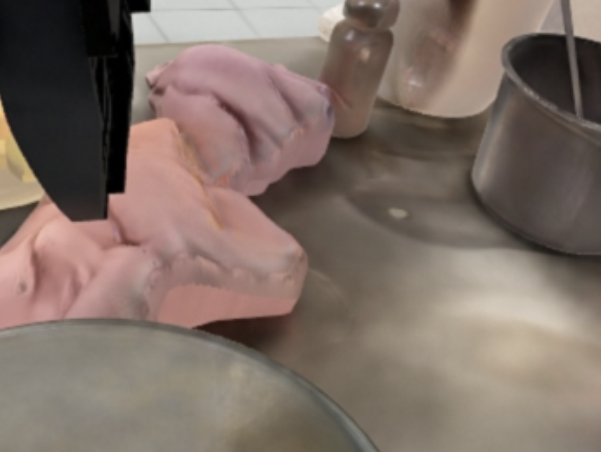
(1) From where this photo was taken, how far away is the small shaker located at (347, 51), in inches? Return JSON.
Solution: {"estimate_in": 19.6}
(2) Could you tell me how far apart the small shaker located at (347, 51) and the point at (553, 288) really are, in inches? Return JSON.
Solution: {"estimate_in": 7.1}
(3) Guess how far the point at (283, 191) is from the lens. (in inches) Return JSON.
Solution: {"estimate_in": 18.9}
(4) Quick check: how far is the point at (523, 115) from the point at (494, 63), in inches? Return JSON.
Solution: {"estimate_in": 4.0}
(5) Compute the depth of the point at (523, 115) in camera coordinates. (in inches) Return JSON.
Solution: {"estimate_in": 17.9}
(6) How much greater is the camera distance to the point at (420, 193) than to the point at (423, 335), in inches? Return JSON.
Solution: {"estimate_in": 3.7}
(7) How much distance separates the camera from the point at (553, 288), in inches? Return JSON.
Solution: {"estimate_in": 18.0}
